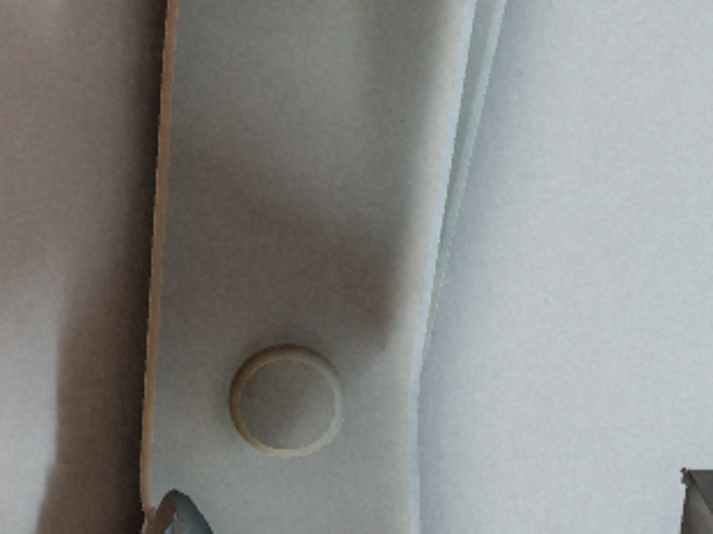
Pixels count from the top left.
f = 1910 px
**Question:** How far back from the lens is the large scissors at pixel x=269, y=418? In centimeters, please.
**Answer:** 12.8

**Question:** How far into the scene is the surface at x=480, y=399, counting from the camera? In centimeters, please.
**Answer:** 13.9

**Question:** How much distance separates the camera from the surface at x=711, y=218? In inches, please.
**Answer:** 5.4

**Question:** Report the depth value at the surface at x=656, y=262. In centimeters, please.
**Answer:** 13.7

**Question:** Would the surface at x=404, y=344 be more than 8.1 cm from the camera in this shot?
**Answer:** yes

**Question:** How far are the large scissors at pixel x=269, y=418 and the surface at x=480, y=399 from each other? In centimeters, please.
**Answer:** 1.9

